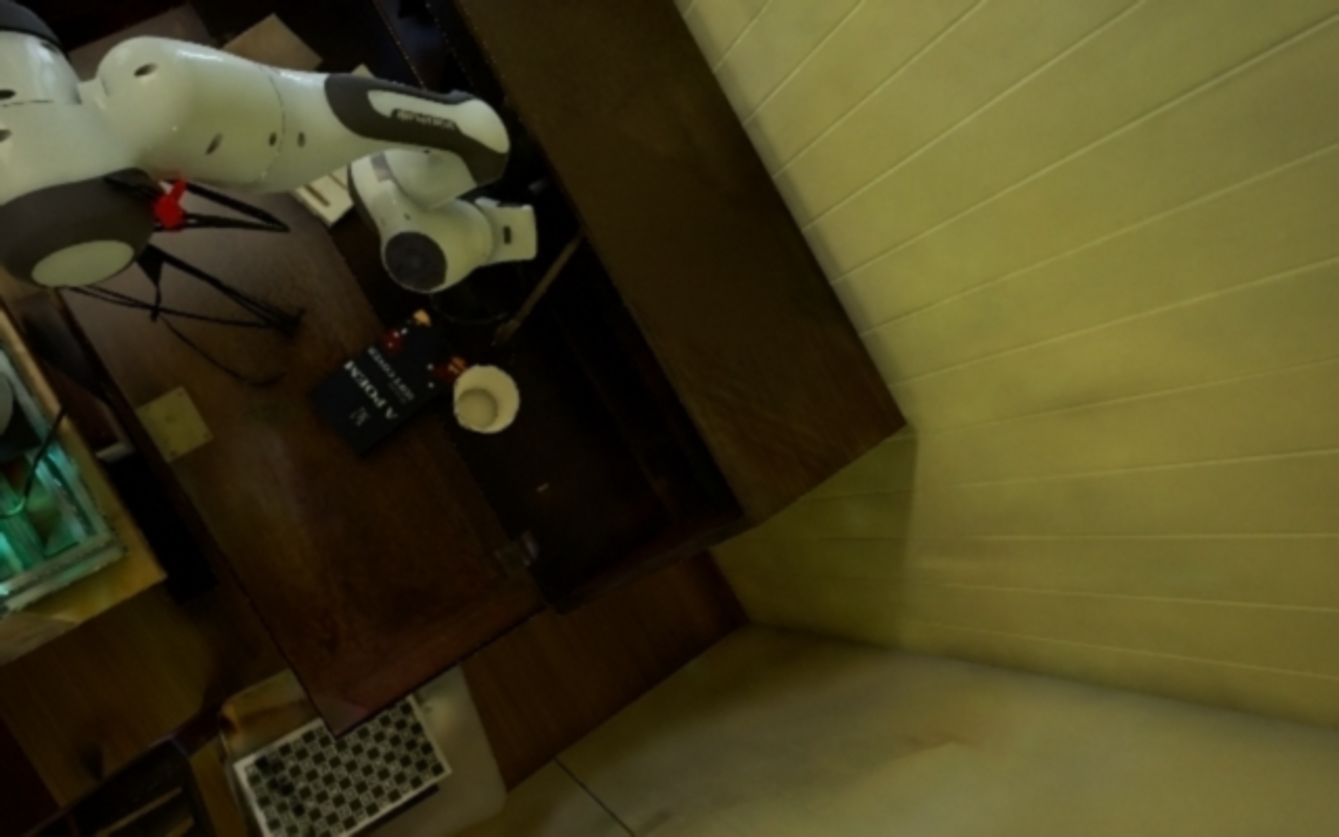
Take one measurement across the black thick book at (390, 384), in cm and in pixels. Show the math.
Real size: about 11.3 cm
Endpoints: (364, 351), (416, 417)
Size in the image = sqrt((416 - 364)^2 + (417 - 351)^2) = 84 px
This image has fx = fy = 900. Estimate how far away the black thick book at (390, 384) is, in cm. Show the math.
Distance from the camera = focal length * real size / size in the image = 900 * 11.3 / 84 = 121.1 cm
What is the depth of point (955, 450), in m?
1.226
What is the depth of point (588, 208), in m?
1.114
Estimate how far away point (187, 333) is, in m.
1.201
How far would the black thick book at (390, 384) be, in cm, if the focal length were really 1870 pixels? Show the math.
Distance from the camera = focal length * real size / size in the image = 1870 * 11.3 / 84 = 251.6 cm
